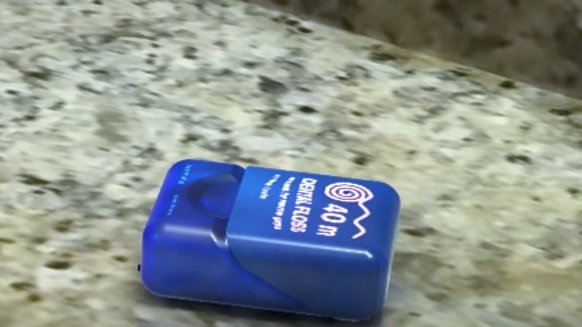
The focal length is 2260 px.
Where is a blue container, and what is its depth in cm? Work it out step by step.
Position in the image: (199, 240)
Edges: (147, 222), (394, 254)
Size in pixels = √((394 − 147)² + (254 − 222)²) = 249 px
Physical size ≈ 5.2 cm
Distance from the camera = focal length × physical size ÷ size in pixels = 2260 × 5.2 ÷ 249 = 47.2 cm
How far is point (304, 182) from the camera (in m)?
0.492
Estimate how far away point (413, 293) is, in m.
0.486
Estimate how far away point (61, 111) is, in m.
0.563
